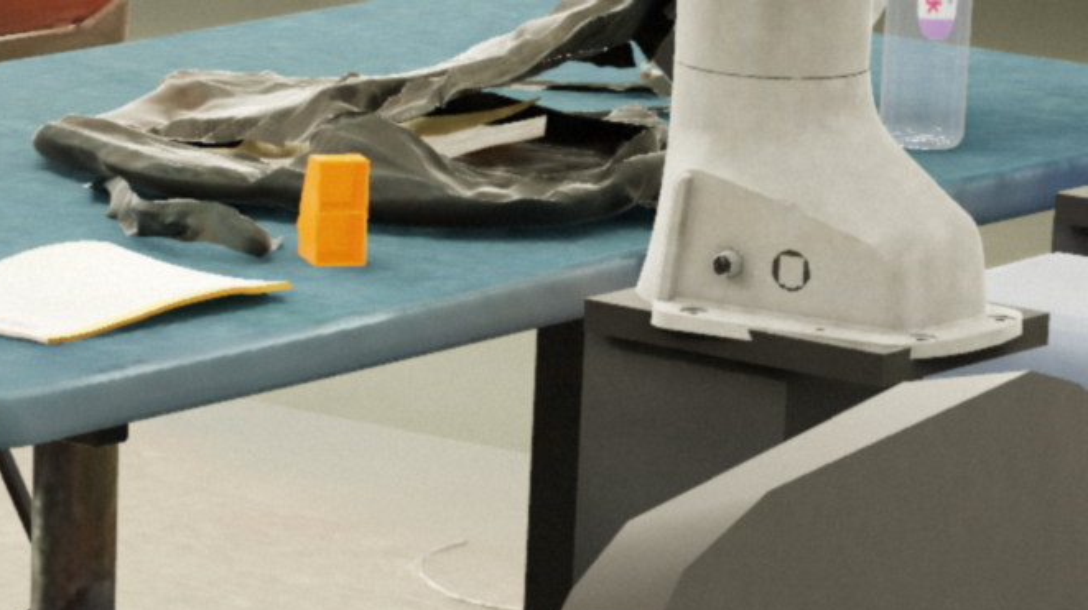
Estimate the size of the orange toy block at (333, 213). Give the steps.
Actual span ≈ 6.6 cm
Endpoints: (333, 154), (333, 265)
Span in the image = 265 - 154 = 111 px
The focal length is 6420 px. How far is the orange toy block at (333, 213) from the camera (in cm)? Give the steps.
Depth = focal length * actual span / span in the image = 6420 * 6.6 / 111 = 381.7 cm
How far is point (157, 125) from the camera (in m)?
4.146
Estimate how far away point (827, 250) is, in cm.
356.2
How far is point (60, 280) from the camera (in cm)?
367.3
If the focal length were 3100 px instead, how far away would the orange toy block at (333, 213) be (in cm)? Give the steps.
Depth = focal length * actual span / span in the image = 3100 * 6.6 / 111 = 184.3 cm
